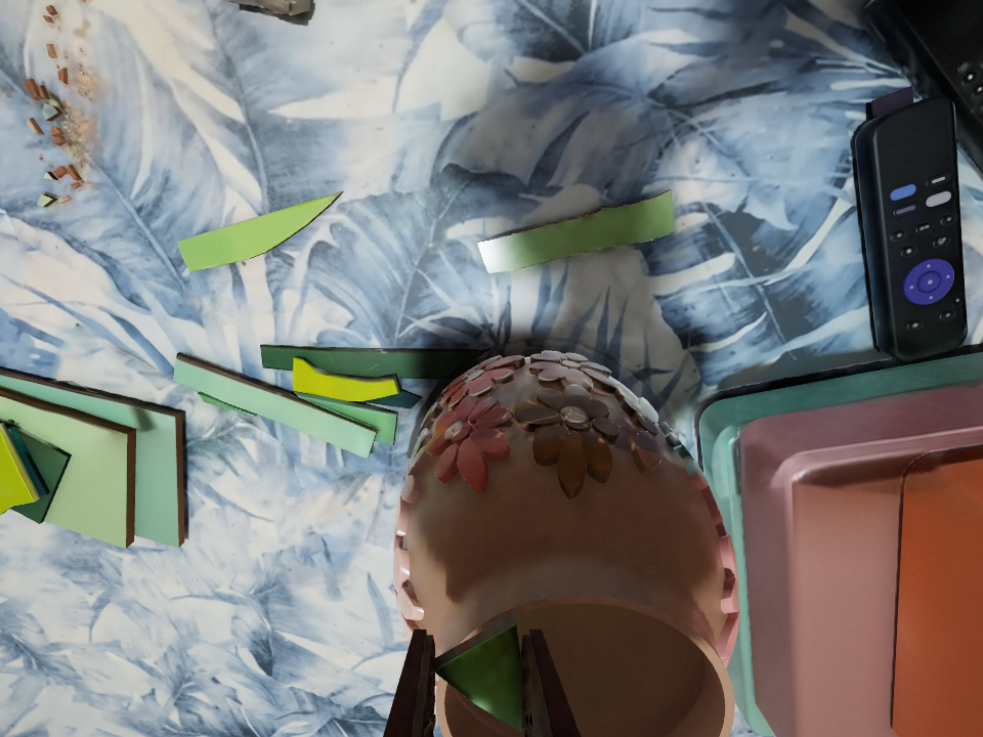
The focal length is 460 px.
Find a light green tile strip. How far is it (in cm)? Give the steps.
Pixel: (633, 216)
Endpoints: (483, 262), (672, 211)
Size in the image = sqrt((672 - 483)^2 + (262 - 211)^2) = 196 px
Real size ≈ 11.6 cm
Distance = focal length * real size / size in the image = 460 * 11.6 / 196 = 27.2 cm
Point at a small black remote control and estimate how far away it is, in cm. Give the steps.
Pixel: (921, 266)
Endpoints: (903, 89), (918, 359)
Size in the image = sqrt((918 - 903)^2 + (359 - 89)^2) = 270 px
Real size ≈ 15.0 cm
Distance = focal length * real size / size in the image = 460 * 15.0 / 270 = 25.6 cm
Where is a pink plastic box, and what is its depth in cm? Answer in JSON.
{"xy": [825, 579], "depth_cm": 23.2}
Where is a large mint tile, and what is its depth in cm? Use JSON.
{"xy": [163, 447], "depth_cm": 33.6}
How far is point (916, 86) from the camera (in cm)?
24.8
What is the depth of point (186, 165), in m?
0.289
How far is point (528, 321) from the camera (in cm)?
30.3
